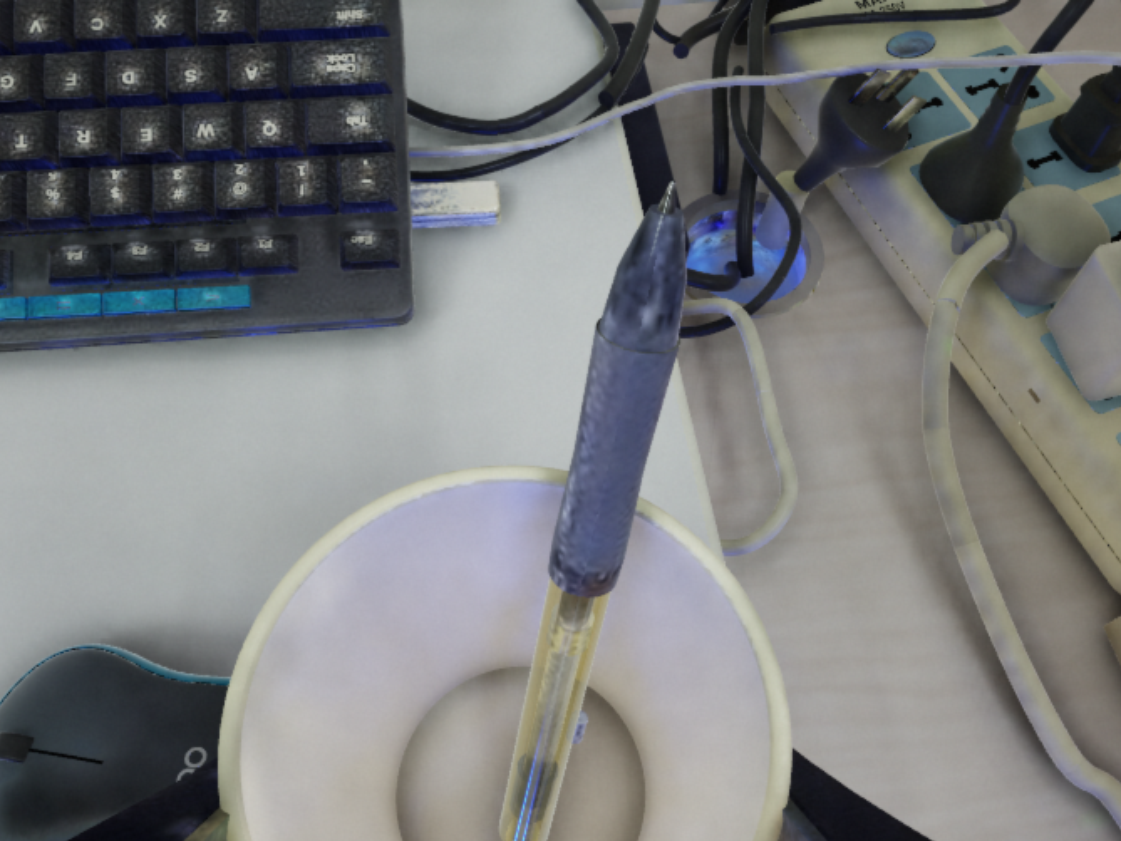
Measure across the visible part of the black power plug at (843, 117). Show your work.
Actual size ≈ 3.2 cm
Endpoints: (827, 90), (872, 167)
Size in the image = sqrt((872 - 827)^2 + (167 - 90)^2) = 89 px
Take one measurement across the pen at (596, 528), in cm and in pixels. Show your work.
Actual size ≈ 1.1 cm
Endpoints: (556, 521), (629, 535)
Size in the image = sqrt((629 - 556)^2 + (535 - 521)^2) = 74 px
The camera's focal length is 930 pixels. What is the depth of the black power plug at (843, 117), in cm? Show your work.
Depth = focal length * actual size / size in the image = 930 * 3.2 / 89 = 33.4 cm
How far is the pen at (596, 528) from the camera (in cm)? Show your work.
Depth = focal length * actual size / size in the image = 930 * 1.1 / 74 = 13.8 cm
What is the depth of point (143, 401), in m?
0.286
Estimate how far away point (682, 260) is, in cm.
11.0
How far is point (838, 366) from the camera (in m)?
0.358
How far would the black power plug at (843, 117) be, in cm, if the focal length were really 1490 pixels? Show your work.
Depth = focal length * actual size / size in the image = 1490 * 3.2 / 89 = 53.6 cm
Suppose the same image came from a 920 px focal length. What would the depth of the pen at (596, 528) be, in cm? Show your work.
Depth = focal length * actual size / size in the image = 920 * 1.1 / 74 = 13.7 cm
